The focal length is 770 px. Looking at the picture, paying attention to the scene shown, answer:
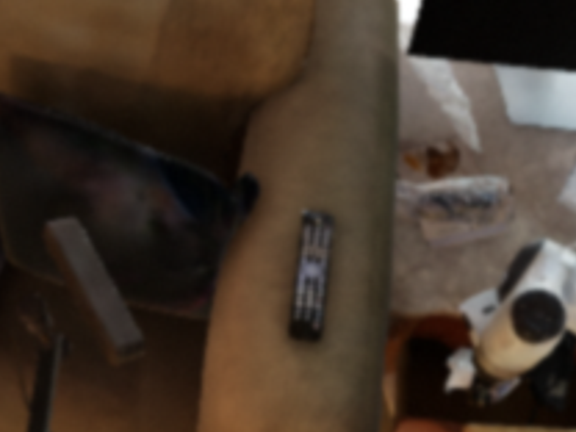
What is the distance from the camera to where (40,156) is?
47.70 inches

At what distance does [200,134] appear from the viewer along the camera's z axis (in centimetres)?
140.0

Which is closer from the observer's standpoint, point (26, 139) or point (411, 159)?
point (26, 139)

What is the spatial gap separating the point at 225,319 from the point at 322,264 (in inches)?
6.88

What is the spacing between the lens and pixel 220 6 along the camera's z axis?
129.2cm

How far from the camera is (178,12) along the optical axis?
1.297m

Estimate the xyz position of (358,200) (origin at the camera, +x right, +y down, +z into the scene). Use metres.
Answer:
(0.114, -0.023, 1.243)

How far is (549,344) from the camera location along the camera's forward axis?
0.970 meters

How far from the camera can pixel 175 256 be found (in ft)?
3.955

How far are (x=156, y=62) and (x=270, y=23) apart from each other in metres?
0.201

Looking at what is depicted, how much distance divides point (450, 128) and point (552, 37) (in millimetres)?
245

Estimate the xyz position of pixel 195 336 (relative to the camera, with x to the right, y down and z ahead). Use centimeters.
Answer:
(-17.0, 22.4, 142.0)

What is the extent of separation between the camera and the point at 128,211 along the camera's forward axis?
1191mm

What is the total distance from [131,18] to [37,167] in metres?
0.294

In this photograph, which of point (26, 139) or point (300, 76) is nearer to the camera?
point (26, 139)

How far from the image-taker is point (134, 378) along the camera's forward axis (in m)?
1.372
